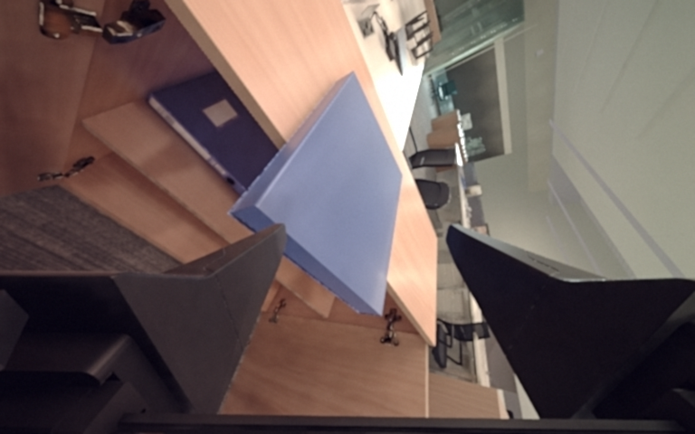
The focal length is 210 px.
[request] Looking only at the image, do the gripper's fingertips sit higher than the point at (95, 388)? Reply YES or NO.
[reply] YES
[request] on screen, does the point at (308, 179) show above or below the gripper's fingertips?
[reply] above
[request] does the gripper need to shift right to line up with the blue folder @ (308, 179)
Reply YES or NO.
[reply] NO
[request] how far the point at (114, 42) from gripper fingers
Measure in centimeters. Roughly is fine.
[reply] 37 cm
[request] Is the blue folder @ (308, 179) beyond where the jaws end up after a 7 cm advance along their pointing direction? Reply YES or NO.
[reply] YES
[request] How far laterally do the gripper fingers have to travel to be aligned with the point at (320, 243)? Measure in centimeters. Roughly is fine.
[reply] left: 4 cm
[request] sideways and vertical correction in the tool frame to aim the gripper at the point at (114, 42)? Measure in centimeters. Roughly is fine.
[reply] left: 28 cm / up: 13 cm
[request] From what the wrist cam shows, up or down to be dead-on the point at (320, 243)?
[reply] down
